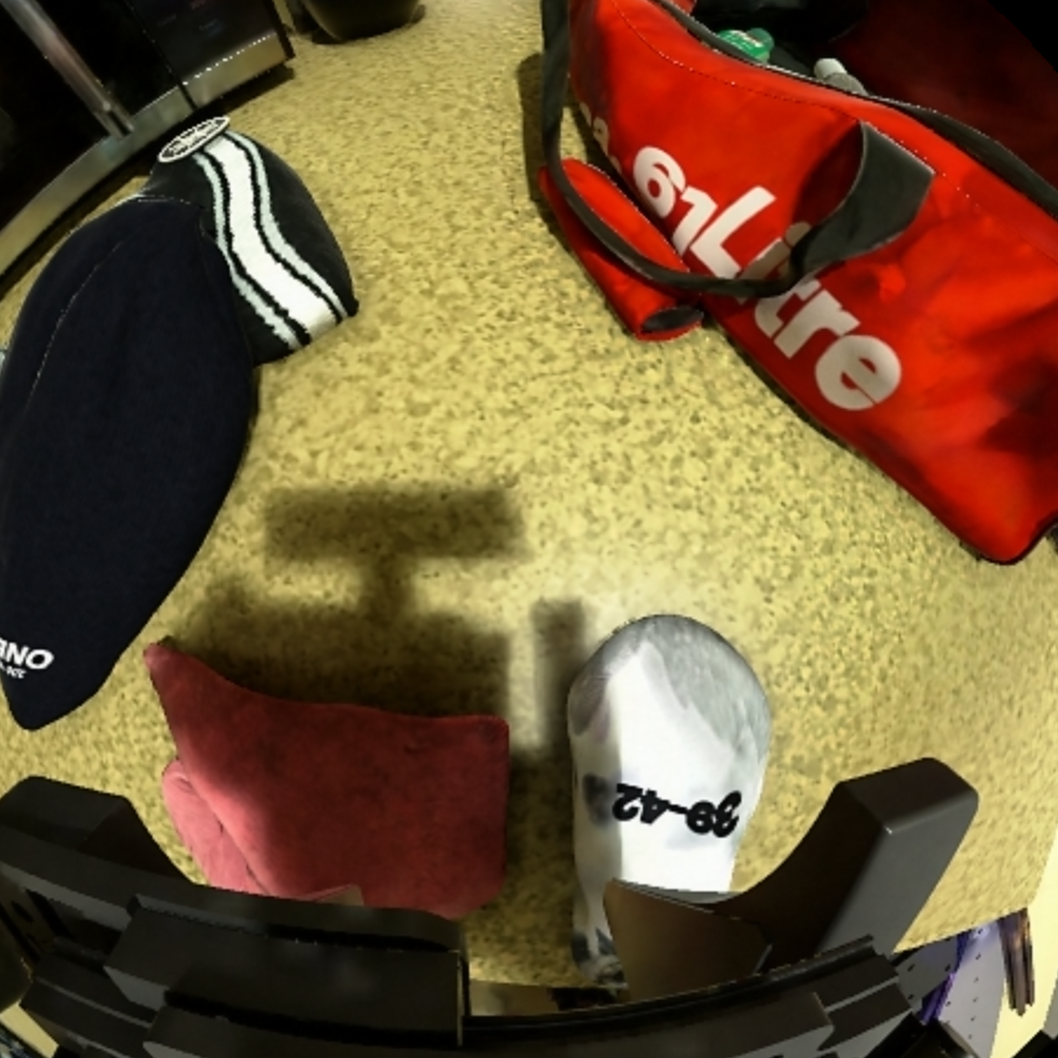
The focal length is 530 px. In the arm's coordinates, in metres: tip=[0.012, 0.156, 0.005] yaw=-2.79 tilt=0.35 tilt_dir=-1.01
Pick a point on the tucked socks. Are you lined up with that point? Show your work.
Tucked socks: pixel (641, 702)
Spot straight below the gripper: (491, 836)
Gap right in the image ≈ 0.055 m
Gap up in the image ≈ 0.053 m
Image right, in the arm's axes = (cos(yaw), sin(yaw)) = (cos(-2.79), sin(-2.79)) = (-0.939, -0.344)
Image up, in the arm's axes = (-sin(yaw), cos(yaw)) = (0.344, -0.939)
Move = gap right * image right + gap up * image up = 0.055 * (-0.939, -0.344) + 0.053 * (0.344, -0.939) = (-0.033, -0.069) m
Goal = tip + move = (0.012, 0.156) + (-0.033, -0.069) = (-0.021, 0.087) m
Distance to move = sqrt((-0.033)^2 + (-0.069)^2) = 0.076 m
Lined up (within 0.02 m)? 0.076 >= 0.02, so no
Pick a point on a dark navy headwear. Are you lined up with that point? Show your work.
Dark navy headwear: pixel (153, 338)
Spot straight below the gripper: (491, 836)
Gap right in the image ≈ -0.128 m
Gap up in the image ≈ 0.195 m
Image right, in the arm's axes = (cos(yaw), sin(yaw)) = (cos(-2.79), sin(-2.79)) = (-0.939, -0.344)
Image up, in the arm's axes = (-sin(yaw), cos(yaw)) = (0.344, -0.939)
Move = gap right * image right + gap up * image up = -0.128 * (-0.939, -0.344) + 0.195 * (0.344, -0.939) = (0.187, -0.139) m
Goal = tip + move = (0.012, 0.156) + (0.187, -0.139) = (0.199, 0.017) m
Distance to move = sqrt(0.187^2 + (-0.139)^2) = 0.233 m
Lined up (within 0.02 m)? 0.233 >= 0.02, so no
